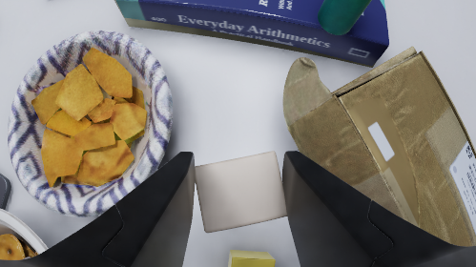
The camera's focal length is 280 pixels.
Operator: Teleop here, how wide is the plain wooden block at (259, 191) so I can set the jaws?
Robot: 2.7 centimeters
Operator: What distance is the plain wooden block at (259, 191) from the camera at?
Robot: 8.4 centimeters
